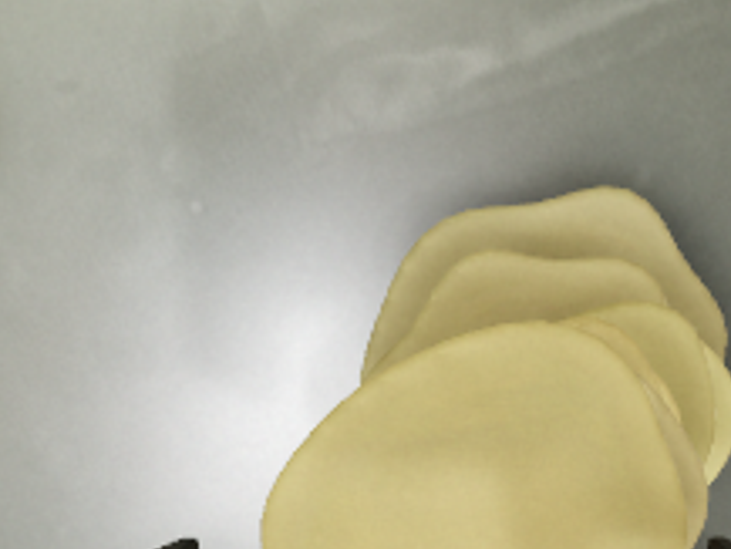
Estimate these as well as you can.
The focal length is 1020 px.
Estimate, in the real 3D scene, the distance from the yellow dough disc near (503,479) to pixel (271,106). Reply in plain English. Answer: In the real scene, the yellow dough disc near (503,479) and pixel (271,106) are separated by 85mm, point to point.
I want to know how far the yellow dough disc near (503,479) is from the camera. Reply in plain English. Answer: The camera sees the yellow dough disc near (503,479) at a depth of 187mm.
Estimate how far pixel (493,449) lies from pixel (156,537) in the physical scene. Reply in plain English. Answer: Pixel (156,537) and pixel (493,449) sit about 90mm from each other.
